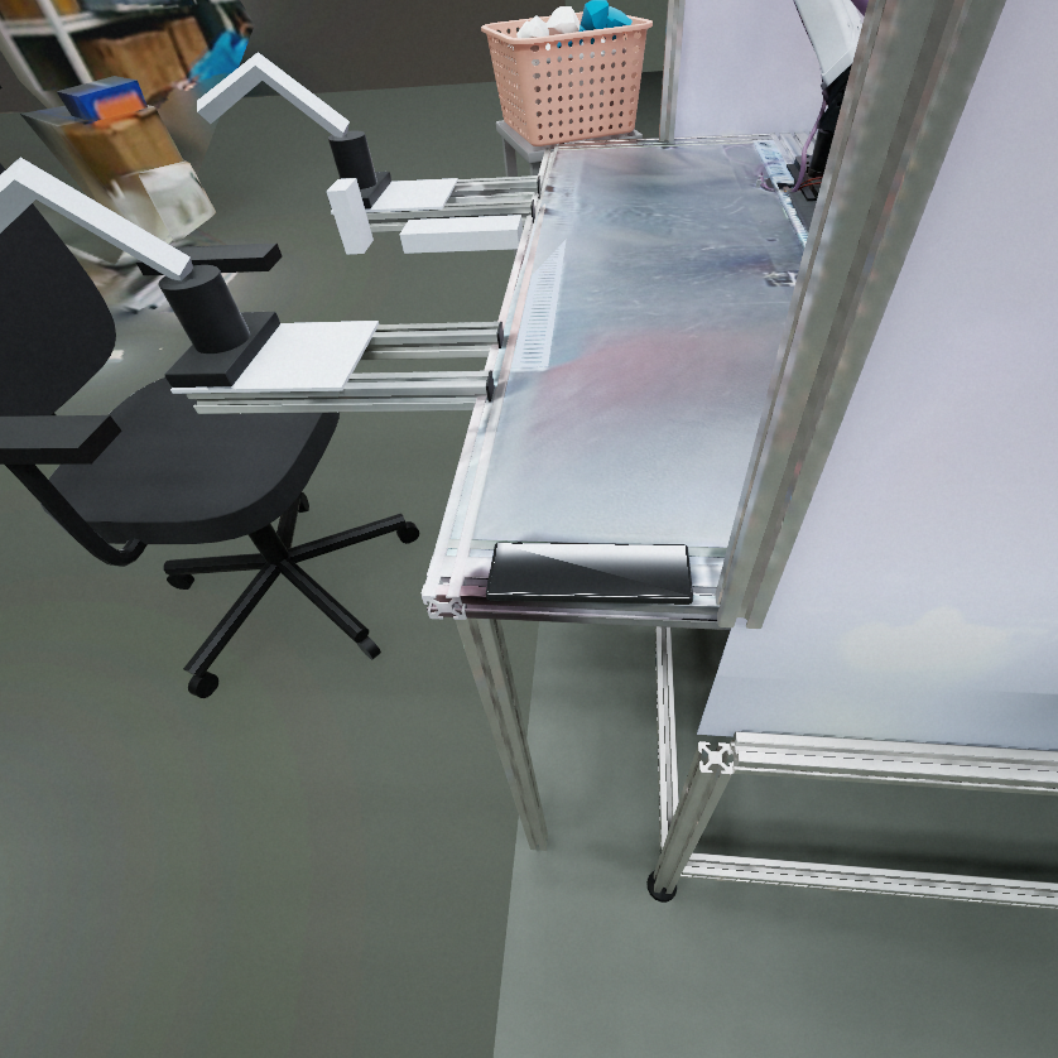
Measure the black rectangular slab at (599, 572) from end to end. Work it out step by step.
True size ≈ 15.1 cm
Edge pixels: (490, 570), (691, 574)
Apparent size = √((691 − 490)² + (574 − 570)²) = 201 px
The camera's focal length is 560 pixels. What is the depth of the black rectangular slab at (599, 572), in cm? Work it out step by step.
Distance from the camera = focal length × true size ÷ apparent size = 560 × 15.1 ÷ 201 = 42.1 cm
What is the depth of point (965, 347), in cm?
24.3
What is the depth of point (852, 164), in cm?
18.9
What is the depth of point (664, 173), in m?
1.037
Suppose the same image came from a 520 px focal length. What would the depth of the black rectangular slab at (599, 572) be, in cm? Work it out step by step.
Distance from the camera = focal length × true size ÷ apparent size = 520 × 15.1 ÷ 201 = 39.1 cm
